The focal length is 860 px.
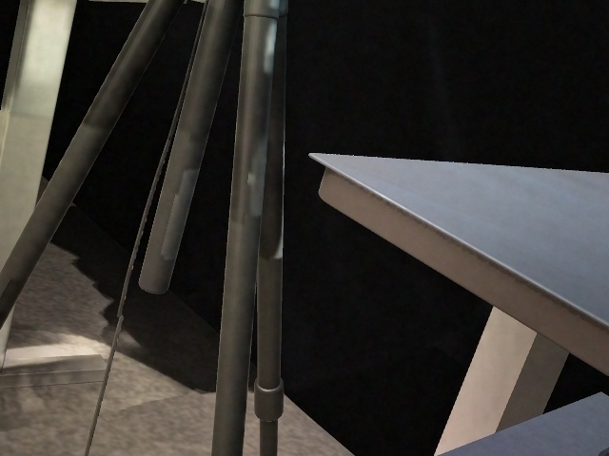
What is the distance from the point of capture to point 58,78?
1.527m

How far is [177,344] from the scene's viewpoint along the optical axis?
6.950 feet

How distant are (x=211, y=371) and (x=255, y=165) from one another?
145.7 centimetres

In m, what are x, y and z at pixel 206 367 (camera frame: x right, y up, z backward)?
(-0.234, -0.335, -2.055)

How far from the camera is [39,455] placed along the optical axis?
1575mm

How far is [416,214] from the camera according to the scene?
21.12 inches

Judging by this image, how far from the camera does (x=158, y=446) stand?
67.21 inches

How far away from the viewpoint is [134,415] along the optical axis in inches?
70.13

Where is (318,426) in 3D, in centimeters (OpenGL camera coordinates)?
(3.2, -45.3, -195.2)

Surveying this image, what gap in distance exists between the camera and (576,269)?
1.721ft

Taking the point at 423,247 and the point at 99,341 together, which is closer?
the point at 423,247

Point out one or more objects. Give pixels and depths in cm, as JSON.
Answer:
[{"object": "light stand", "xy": [252, 161], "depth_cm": 64.8}]

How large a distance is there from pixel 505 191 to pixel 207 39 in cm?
26.6

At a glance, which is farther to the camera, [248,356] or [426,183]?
[248,356]

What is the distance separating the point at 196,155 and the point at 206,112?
0.123ft

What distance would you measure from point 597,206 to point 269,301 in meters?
0.328

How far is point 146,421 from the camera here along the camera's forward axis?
69.84 inches

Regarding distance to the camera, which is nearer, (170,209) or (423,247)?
(423,247)
